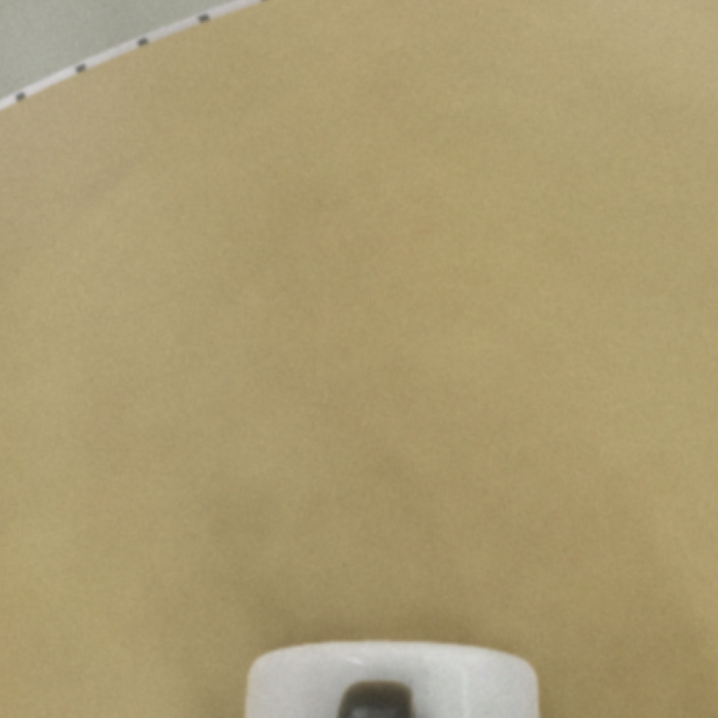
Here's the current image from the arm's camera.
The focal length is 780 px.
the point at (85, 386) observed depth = 32.2 centimetres
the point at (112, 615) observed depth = 27.6 centimetres
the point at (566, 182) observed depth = 36.2 centimetres
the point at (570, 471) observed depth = 29.4 centimetres
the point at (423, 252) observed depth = 34.5 centimetres
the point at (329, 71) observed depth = 40.5 centimetres
